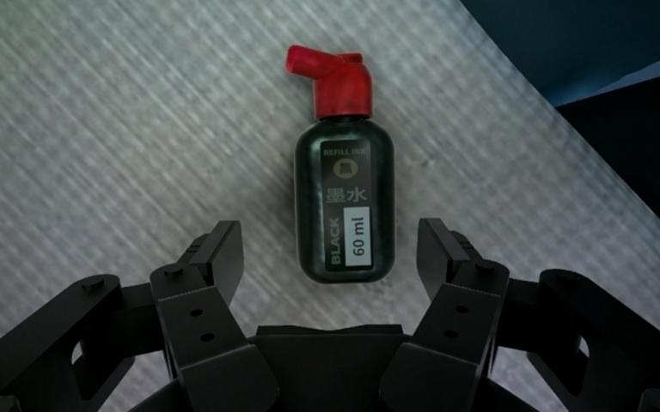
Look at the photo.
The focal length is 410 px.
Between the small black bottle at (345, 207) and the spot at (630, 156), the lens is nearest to the small black bottle at (345, 207).
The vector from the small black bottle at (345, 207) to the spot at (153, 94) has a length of 0.117 meters.
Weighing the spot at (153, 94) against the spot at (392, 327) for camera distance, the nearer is the spot at (392, 327).
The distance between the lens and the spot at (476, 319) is 0.078 meters.
